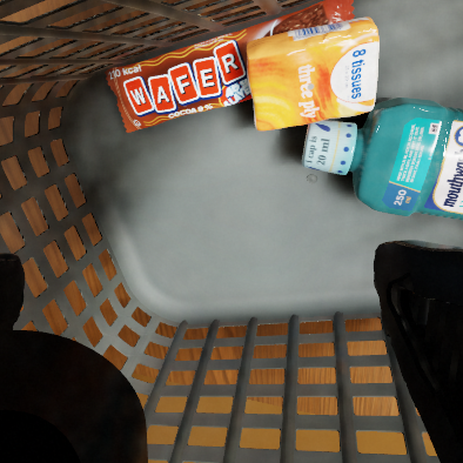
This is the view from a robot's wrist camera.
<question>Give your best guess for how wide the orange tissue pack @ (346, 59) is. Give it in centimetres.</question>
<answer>7.4 cm</answer>
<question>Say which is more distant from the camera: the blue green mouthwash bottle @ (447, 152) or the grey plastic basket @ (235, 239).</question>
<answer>the grey plastic basket</answer>
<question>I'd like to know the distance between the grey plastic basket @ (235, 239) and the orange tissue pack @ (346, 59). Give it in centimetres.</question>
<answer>16.7 cm</answer>
